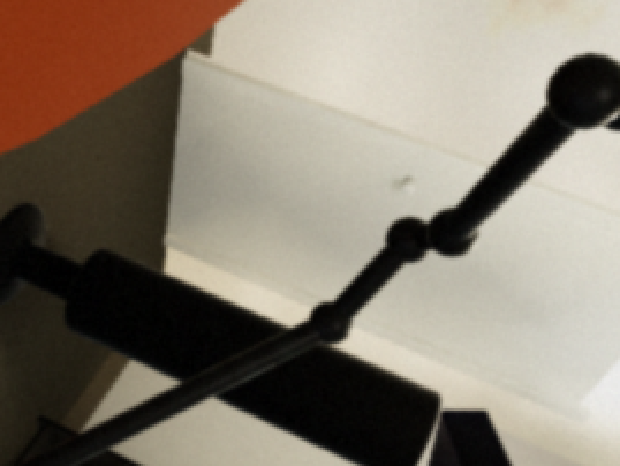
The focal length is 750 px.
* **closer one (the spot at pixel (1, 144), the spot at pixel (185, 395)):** the spot at pixel (1, 144)
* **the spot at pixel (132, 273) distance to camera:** 2051 millimetres
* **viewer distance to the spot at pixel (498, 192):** 470 millimetres
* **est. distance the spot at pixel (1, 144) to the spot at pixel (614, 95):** 375 millimetres
